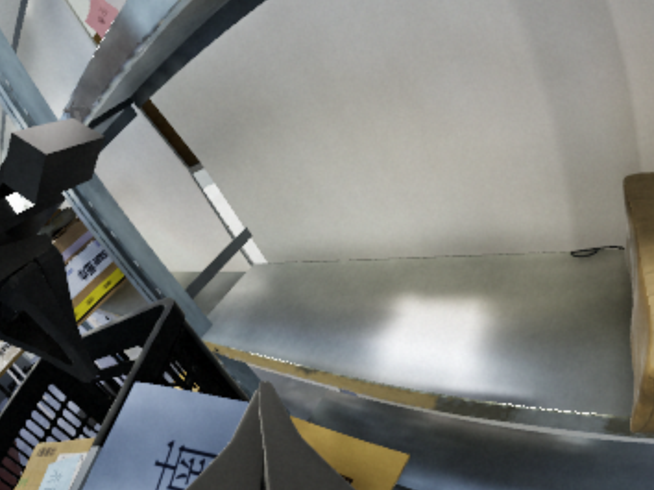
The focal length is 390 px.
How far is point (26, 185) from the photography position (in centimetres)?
12.0

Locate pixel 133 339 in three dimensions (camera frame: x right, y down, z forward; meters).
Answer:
(-0.254, 0.127, 0.455)

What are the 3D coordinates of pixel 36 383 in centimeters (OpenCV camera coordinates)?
(-45.3, 22.3, 45.6)

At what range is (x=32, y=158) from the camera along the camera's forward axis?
115 mm

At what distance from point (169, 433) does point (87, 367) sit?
123mm

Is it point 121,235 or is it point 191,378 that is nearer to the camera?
point 191,378

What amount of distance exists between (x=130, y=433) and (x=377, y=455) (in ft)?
0.971

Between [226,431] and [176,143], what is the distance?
60.4cm

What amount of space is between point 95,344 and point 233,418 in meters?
0.306

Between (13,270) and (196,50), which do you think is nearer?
(13,270)

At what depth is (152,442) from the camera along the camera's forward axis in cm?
25.7

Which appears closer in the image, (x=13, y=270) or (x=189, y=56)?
(x=13, y=270)

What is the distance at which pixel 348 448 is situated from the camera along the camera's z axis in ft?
1.473

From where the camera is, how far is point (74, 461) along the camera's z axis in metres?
0.322

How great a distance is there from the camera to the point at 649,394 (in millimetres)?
168

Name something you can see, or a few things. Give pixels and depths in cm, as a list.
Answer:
- black plastic crate [170, 450]: 25.7 cm

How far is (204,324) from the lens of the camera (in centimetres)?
61.9

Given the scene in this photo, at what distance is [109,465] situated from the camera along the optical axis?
0.751ft
